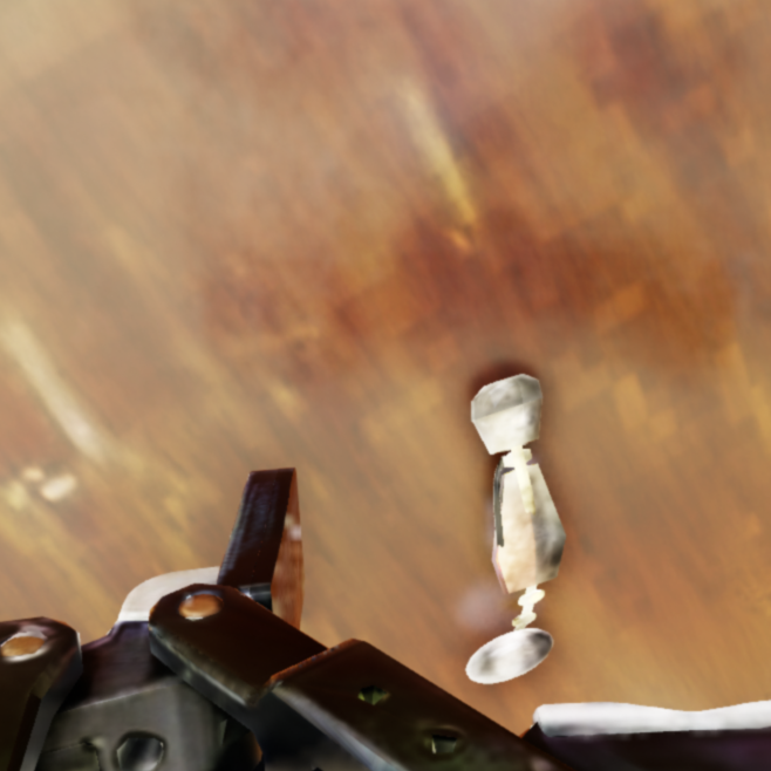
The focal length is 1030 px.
[request] gripper-frame offset to the spot at [150, 39] (inches)? A rough figure will do.
[reply] 3 inches to the left, 3 inches up and 1 inch forward.
